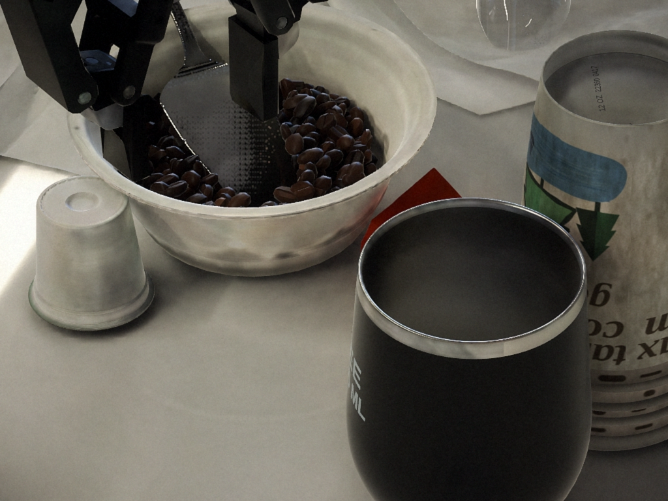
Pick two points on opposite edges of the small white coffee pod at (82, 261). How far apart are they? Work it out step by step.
Actual size: about 6.3 cm
Endpoints: (58, 180), (102, 329)
Size in the image = sqrt((102 - 58)^2 + (329 - 180)^2) = 155 px
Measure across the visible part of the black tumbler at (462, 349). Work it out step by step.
Actual size: about 8.3 cm
Endpoints: (350, 349), (589, 349)
Size in the image = 589 - 350 = 239 px
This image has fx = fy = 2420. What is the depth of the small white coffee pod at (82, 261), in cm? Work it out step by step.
Distance from the camera = focal length * actual size / size in the image = 2420 * 6.3 / 155 = 98.4 cm
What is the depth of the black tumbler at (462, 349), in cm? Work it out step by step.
Distance from the camera = focal length * actual size / size in the image = 2420 * 8.3 / 239 = 84.0 cm
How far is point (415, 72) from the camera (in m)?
1.028
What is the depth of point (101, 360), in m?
0.976
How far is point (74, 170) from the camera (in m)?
1.068
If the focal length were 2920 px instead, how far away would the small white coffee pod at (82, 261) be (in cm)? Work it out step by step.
Distance from the camera = focal length * actual size / size in the image = 2920 * 6.3 / 155 = 118.7 cm
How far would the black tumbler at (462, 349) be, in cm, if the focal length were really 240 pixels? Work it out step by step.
Distance from the camera = focal length * actual size / size in the image = 240 * 8.3 / 239 = 8.3 cm
